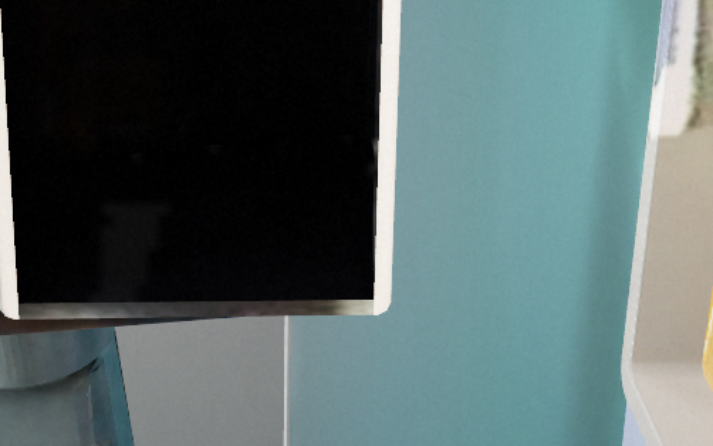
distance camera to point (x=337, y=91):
15.6cm
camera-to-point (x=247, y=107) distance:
15.4cm
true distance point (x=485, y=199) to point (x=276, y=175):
60.8cm
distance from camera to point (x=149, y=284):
12.8cm
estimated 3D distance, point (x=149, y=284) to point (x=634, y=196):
38.5cm
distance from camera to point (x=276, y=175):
14.9cm
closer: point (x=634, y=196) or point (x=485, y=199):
point (x=634, y=196)
